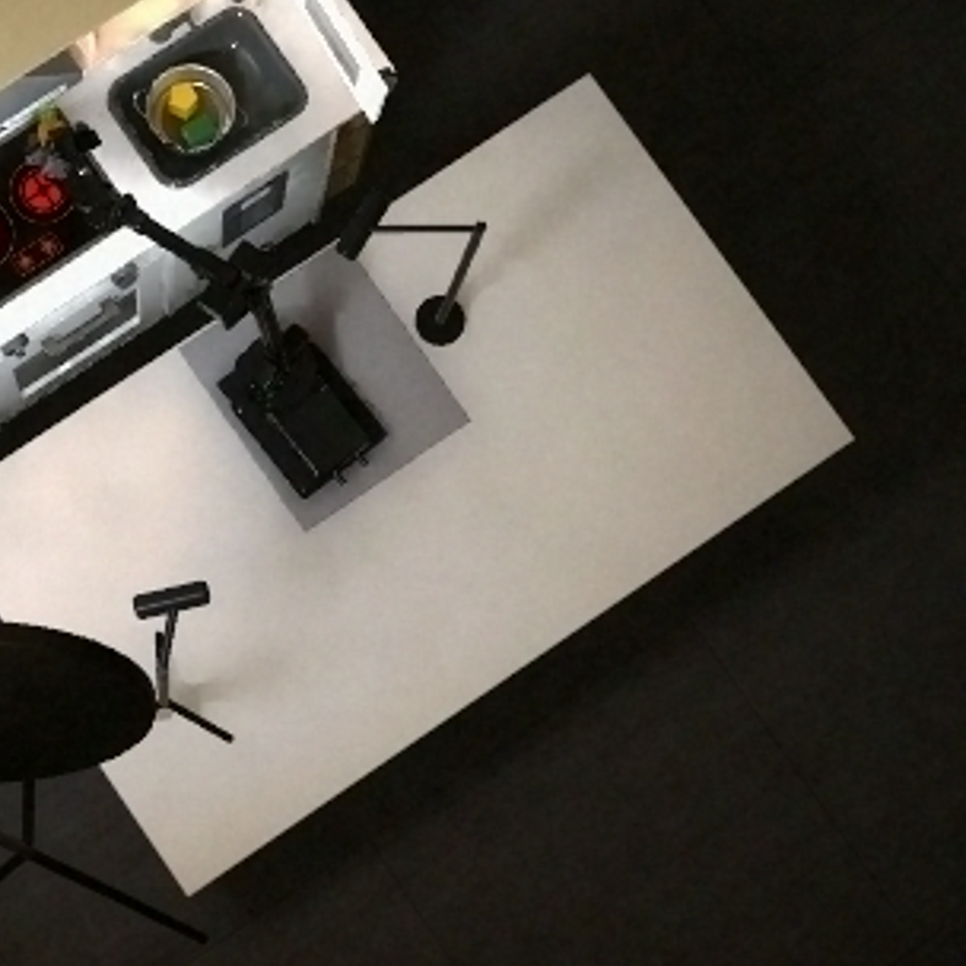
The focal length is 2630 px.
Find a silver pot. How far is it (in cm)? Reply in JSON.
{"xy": [214, 100], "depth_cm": 363.2}
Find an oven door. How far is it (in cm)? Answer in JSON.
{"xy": [103, 338], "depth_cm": 396.4}
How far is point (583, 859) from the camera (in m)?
3.977
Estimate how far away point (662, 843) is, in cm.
398.4
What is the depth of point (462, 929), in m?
3.957
